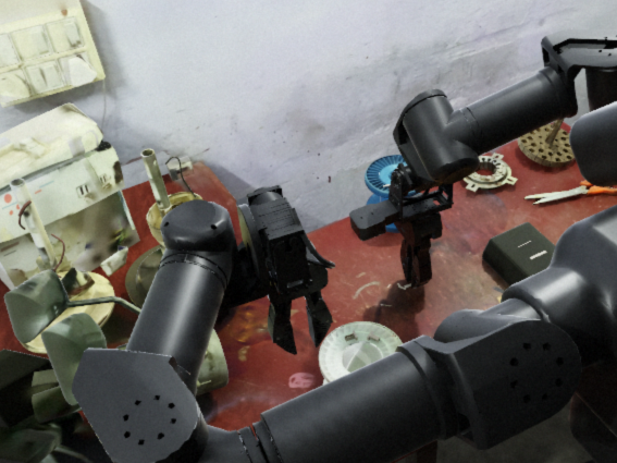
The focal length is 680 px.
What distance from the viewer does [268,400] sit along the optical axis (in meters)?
1.123

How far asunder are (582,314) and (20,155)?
92.6cm

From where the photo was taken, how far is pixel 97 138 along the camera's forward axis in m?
1.220

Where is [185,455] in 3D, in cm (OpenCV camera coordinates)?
(-9.5, 17.4, 53.2)

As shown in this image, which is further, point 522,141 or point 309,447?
point 522,141

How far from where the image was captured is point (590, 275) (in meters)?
0.618

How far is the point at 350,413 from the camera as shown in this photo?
562 millimetres

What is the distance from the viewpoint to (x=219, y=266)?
0.729 meters

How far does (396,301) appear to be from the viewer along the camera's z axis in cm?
124.8

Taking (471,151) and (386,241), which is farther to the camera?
(386,241)

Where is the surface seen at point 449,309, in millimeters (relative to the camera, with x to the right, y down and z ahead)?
(257, 142, 1220)

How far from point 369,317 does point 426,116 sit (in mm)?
411

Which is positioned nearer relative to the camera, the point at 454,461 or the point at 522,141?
the point at 522,141

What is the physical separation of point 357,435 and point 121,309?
84.2cm

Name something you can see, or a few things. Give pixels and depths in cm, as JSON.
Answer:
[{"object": "cream stator core", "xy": [485, 184], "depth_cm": 143.6}, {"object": "orange handled scissors", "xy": [554, 197], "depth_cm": 139.6}]

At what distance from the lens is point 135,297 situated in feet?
4.055

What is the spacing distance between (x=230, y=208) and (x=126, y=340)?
37.7 centimetres

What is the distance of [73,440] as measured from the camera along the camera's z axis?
1.107m
